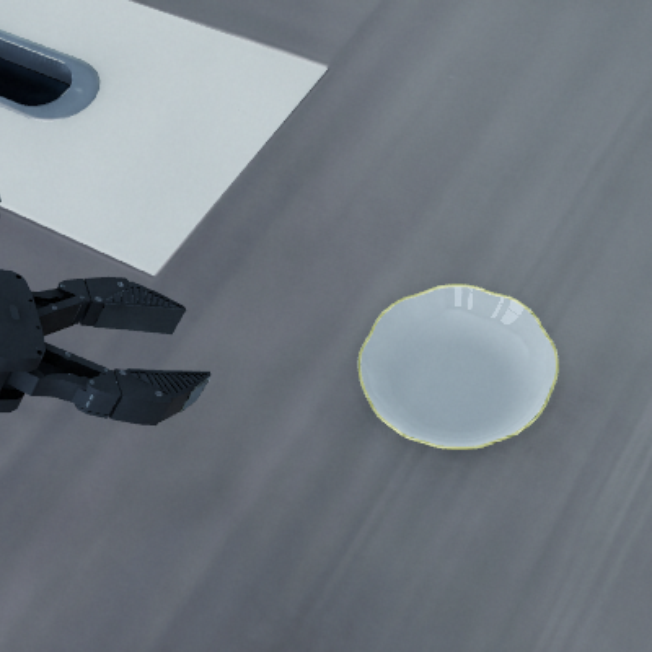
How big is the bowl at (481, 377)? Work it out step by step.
Actual size ~ 15.4 cm
Edges: (365, 339), (550, 395)
Apparent size = sqrt((550 - 365)**2 + (395 - 339)**2) = 193 px
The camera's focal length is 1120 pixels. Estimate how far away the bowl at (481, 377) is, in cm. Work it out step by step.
Depth = focal length * actual size / apparent size = 1120 * 15.4 / 193 = 89.4 cm
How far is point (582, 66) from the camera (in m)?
1.10
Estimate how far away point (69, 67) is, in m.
1.19
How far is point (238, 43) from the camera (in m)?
1.18
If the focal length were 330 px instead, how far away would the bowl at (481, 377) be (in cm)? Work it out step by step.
Depth = focal length * actual size / apparent size = 330 * 15.4 / 193 = 26.3 cm
